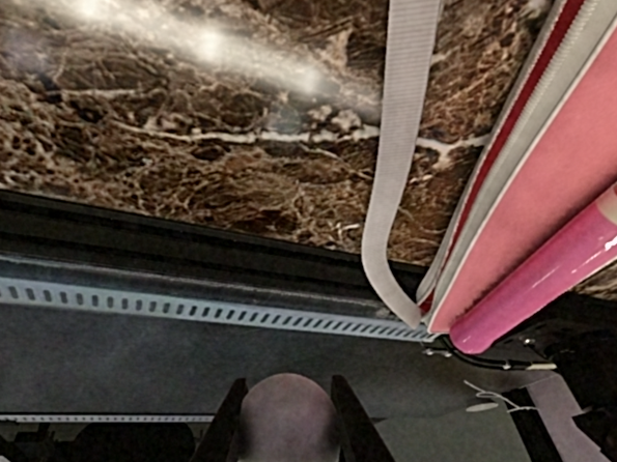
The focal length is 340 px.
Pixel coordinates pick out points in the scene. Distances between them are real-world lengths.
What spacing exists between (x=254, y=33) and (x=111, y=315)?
260 mm

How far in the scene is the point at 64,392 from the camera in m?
0.419

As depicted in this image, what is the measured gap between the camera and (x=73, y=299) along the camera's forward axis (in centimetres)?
25.7

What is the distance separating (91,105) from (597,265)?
0.264 m

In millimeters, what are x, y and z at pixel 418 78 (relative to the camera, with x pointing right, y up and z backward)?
(46, 66, -149)

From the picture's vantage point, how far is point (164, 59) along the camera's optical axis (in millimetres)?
134

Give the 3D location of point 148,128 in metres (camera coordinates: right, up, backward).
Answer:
(-0.078, 0.050, -0.158)

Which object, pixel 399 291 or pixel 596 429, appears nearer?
pixel 399 291

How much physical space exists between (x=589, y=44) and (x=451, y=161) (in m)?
0.080

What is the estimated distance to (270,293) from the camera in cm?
28.5

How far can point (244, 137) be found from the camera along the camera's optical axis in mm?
168

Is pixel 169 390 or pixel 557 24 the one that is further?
pixel 169 390

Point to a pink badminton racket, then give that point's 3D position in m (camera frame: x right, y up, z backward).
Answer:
(544,283), at (0.136, -0.030, -0.210)

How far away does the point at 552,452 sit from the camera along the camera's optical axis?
0.586 meters

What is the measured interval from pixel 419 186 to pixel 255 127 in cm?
10.7

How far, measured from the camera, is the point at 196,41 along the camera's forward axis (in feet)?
0.430

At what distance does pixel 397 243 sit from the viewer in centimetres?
25.6
